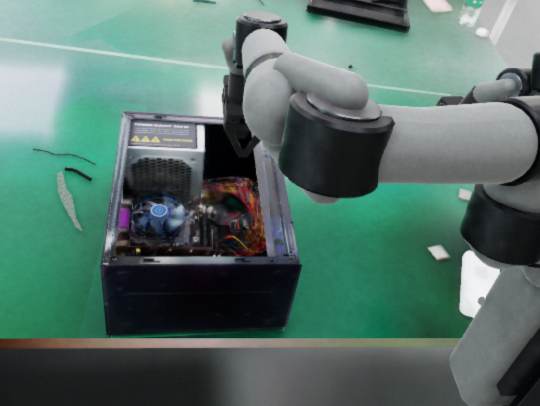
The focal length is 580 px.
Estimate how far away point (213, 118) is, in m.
1.06
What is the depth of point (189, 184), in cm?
104.7
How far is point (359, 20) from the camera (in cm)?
186.5
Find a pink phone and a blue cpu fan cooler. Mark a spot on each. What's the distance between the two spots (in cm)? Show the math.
Pink phone: pixel (438, 1), depth ≈ 210.8 cm
Blue cpu fan cooler: pixel (159, 214), depth ≈ 98.4 cm
Gap in the image plane ≈ 97.8 cm
Depth gap = 210.8 − 98.4 = 112.4 cm
Distance = √(gap in the image plane² + depth gap²) = √(97.8² + 112.4²) = 149.0 cm
